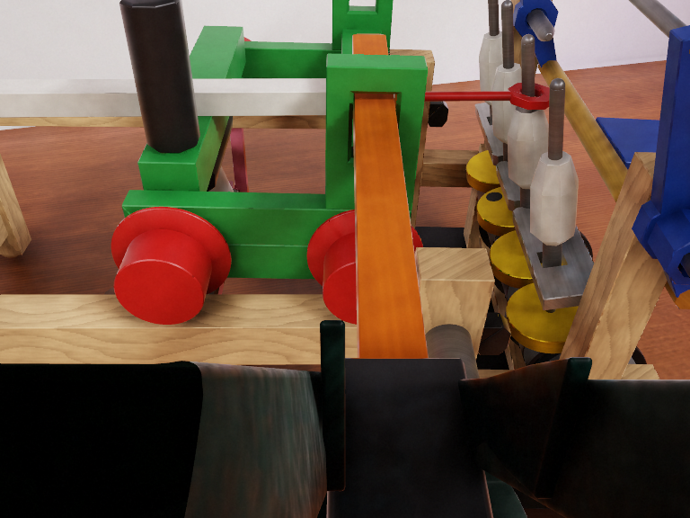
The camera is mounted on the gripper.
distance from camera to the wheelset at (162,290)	16.8 cm
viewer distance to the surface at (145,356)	18.3 cm
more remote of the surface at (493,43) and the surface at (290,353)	the surface at (493,43)
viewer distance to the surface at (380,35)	18.6 cm
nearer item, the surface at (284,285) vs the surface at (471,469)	the surface at (471,469)
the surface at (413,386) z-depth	8.0 cm
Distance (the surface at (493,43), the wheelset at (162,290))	16.7 cm
